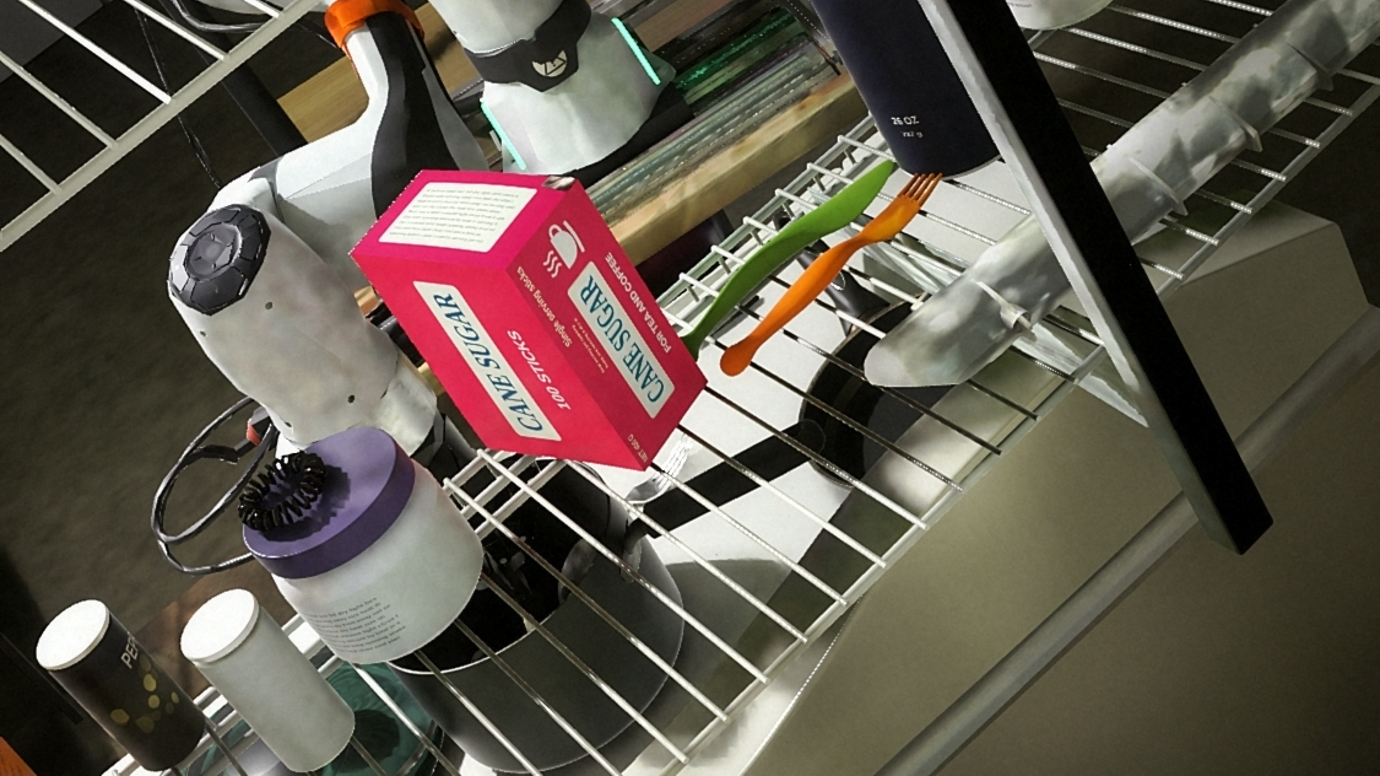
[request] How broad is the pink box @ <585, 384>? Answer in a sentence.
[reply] The span of the pink box @ <585, 384> from edge to edge is 193 mm.
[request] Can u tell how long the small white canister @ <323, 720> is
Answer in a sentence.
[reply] Measured end to end, the small white canister @ <323, 720> is approximately 99 mm.
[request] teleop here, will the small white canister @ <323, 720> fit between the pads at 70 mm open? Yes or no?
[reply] yes
